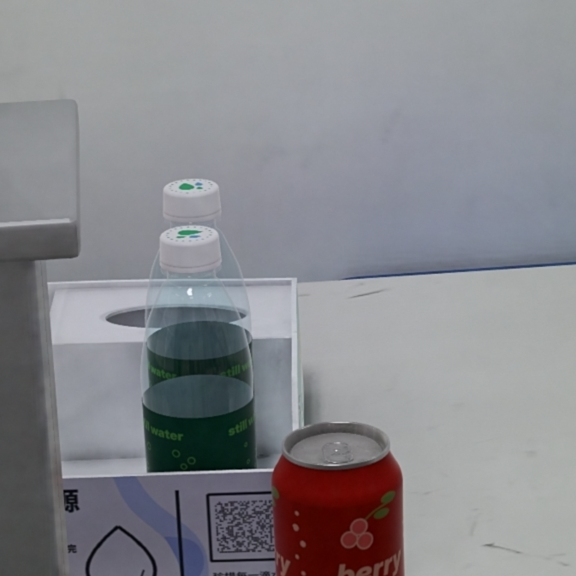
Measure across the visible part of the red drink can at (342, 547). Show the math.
Real size ~ 6.4 cm
Edges: (274, 549), (403, 546)
Size in the image = sqrt((403 - 274)**2 + (549 - 546)**2) = 129 px
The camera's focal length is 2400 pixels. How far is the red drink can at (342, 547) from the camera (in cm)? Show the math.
Distance = focal length * real size / size in the image = 2400 * 6.4 / 129 = 119.1 cm
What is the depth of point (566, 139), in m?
1.888
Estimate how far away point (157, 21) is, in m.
1.825
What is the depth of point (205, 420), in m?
1.270
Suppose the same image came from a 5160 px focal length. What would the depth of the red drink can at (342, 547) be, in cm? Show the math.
Distance = focal length * real size / size in the image = 5160 * 6.4 / 129 = 256.0 cm
